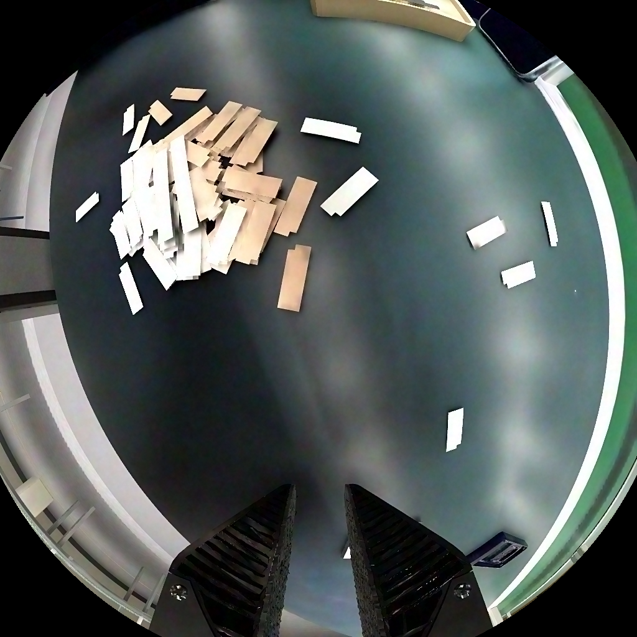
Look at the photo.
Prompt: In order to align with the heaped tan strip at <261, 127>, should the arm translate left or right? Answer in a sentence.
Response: I'd say left.

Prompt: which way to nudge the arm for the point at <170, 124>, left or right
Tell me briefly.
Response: Left, I think.

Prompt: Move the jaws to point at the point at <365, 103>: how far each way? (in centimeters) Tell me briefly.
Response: 1.9cm to the right and 15.4cm up.

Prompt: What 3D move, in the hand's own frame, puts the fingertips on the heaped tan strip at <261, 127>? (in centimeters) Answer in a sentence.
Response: Move the gripper 2.3cm to the left, 13.7cm up and 2.5cm forward.

